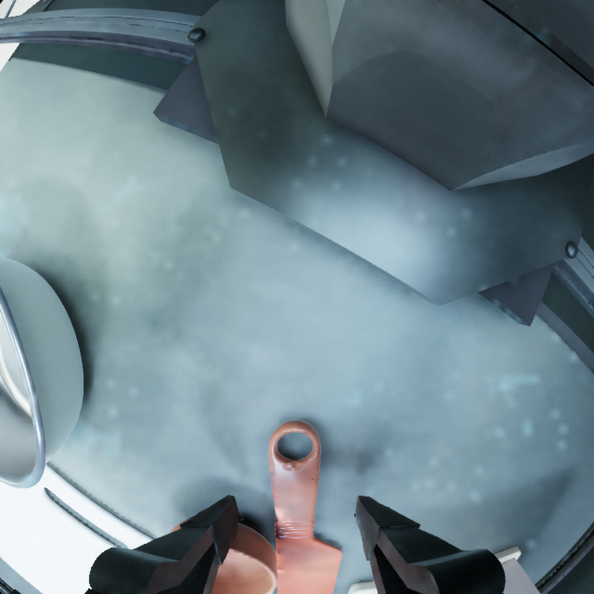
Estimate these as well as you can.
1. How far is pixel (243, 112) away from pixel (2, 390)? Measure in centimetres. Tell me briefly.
They're about 21.7 cm apart.
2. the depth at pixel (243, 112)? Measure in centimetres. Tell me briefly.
Looks like 9.3 cm.
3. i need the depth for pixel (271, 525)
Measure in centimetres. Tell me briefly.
Approximately 13.5 cm.
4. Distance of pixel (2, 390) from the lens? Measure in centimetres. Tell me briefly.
12.2 cm.
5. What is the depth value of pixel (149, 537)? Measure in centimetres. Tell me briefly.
It's 13.3 cm away.
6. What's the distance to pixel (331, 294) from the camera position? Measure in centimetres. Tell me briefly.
Estimated at 12.3 cm.
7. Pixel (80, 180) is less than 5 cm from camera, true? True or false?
false
